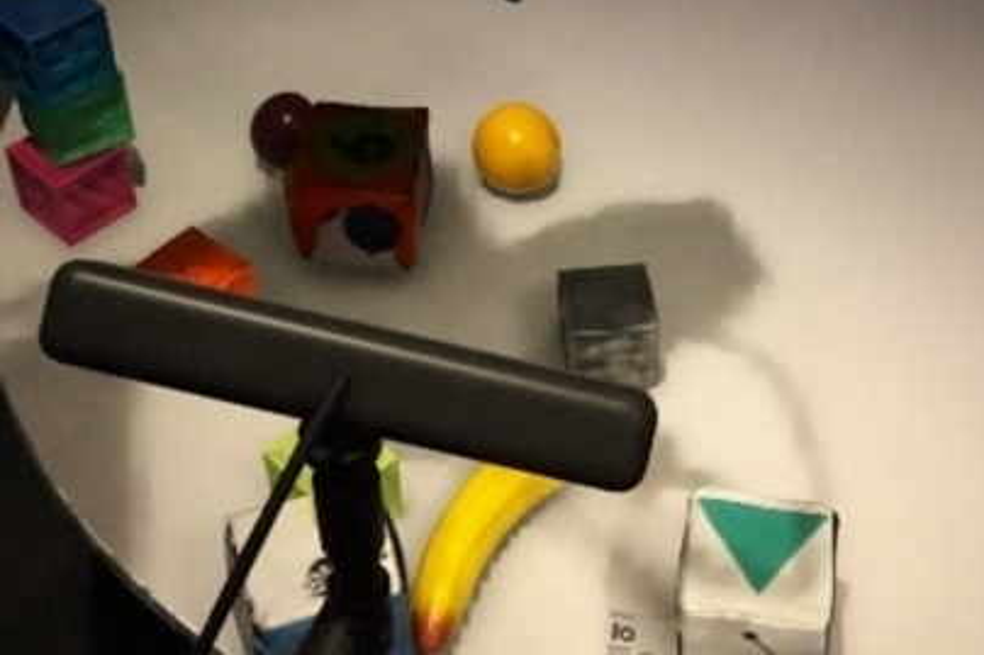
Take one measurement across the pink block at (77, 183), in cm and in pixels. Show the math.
True size ≈ 7.6 cm
Opposite edges: (20, 198), (128, 170)
Size in pixels = √((128 - 20)² + (198 - 170)²) = 112 px
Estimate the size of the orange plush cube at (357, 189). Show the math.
True size ≈ 10.4 cm
Opposite edges: (353, 267), (362, 104)
Size in pixels = √((362 - 353)² + (267 - 104)²) = 163 px
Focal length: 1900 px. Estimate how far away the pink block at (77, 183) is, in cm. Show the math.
Depth = focal length × true size / size in pixels = 1900 × 7.6 / 112 = 128.9 cm
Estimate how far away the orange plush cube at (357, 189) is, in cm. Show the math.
Depth = focal length × true size / size in pixels = 1900 × 10.4 / 163 = 121.2 cm
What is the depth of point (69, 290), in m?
0.53
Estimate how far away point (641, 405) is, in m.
0.53
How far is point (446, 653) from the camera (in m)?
1.02
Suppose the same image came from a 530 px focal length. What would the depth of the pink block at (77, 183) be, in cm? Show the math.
Depth = focal length × true size / size in pixels = 530 × 7.6 / 112 = 36.0 cm
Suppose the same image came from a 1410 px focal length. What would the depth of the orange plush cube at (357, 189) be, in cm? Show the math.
Depth = focal length × true size / size in pixels = 1410 × 10.4 / 163 = 90.0 cm
